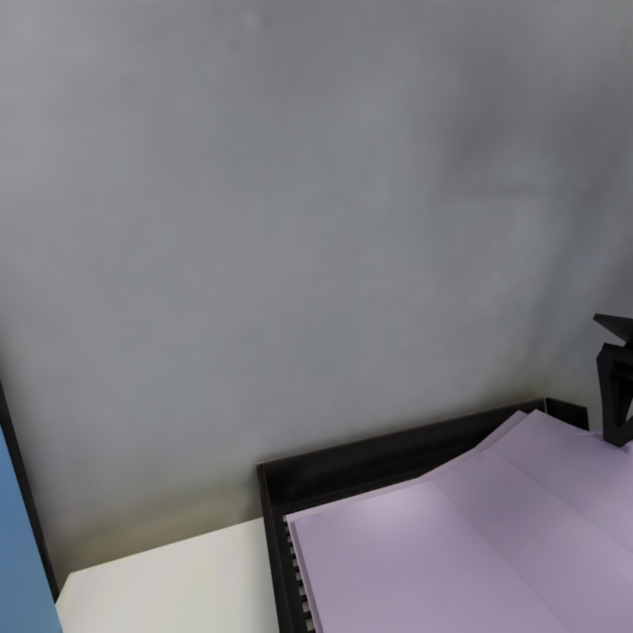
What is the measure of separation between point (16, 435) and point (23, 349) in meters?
0.079

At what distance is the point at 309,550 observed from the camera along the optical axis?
1.018 feet

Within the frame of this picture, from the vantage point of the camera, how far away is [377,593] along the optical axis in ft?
0.872

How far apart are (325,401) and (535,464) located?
0.705ft

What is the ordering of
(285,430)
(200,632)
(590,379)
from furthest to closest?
(590,379)
(285,430)
(200,632)

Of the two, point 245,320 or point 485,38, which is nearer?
point 245,320

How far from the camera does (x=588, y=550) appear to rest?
0.265 metres

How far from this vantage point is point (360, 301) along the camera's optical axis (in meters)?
0.392

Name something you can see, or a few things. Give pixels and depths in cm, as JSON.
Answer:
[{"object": "white paper sheet", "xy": [300, 555], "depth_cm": 31.0}]

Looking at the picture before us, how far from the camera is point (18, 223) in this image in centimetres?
30.0

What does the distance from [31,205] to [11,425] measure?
19.3 cm

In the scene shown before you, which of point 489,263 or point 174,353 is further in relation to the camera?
point 489,263

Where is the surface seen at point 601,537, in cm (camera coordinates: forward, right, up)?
(27.1, 21.6, -16.8)

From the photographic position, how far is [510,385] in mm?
465

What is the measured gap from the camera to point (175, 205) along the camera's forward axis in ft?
1.083

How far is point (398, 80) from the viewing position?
37.0 centimetres

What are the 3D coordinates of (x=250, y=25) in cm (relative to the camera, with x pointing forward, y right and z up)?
(32.6, -6.1, 26.5)

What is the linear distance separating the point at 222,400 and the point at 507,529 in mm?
282
